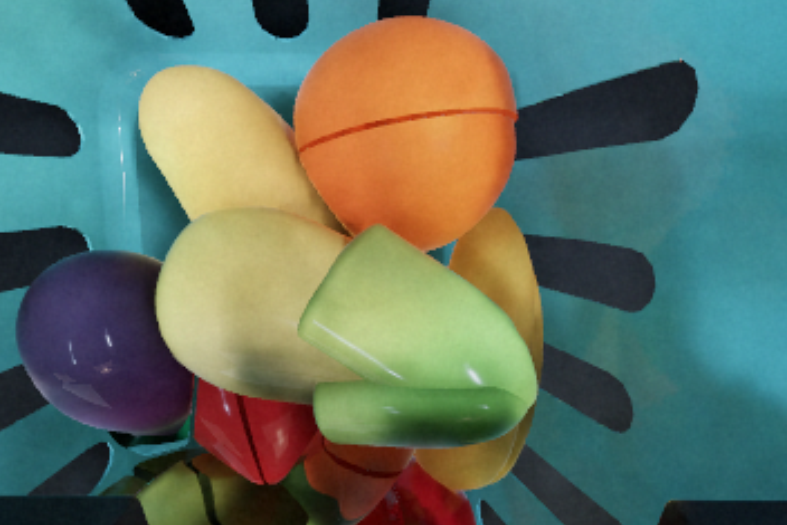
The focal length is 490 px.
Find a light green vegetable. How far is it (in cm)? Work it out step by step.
Position in the image: (372, 347)
Edge pixels: (172, 244), (525, 413)
Apparent span = √((525 − 172)² + (413 − 244)²) = 391 px
Physical span ≈ 7.8 cm
Depth = focal length × physical span ÷ apparent span = 490 × 7.8 ÷ 391 = 9.8 cm
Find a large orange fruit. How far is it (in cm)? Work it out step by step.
Position in the image: (437, 199)
Edge pixels: (326, 200), (511, 170)
Apparent span = √((511 − 326)² + (200 − 170)²) = 187 px
Physical span ≈ 4.5 cm
Depth = focal length × physical span ÷ apparent span = 490 × 4.5 ÷ 187 = 11.8 cm
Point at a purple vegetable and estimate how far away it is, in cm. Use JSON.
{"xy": [97, 342], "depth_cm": 9.7}
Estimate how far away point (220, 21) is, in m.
0.130
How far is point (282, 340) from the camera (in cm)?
9.3
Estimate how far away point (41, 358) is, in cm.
9.6
